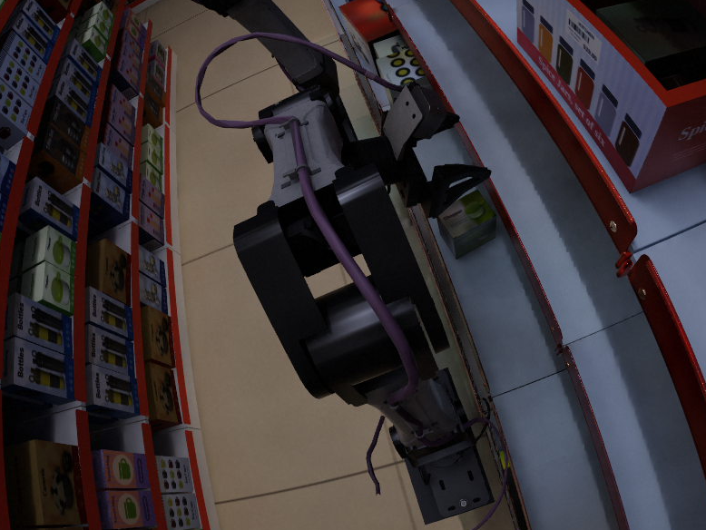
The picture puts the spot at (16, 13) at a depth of 1.4 m.
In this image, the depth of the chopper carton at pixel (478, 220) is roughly 1.0 m.
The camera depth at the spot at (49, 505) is 0.9 m.
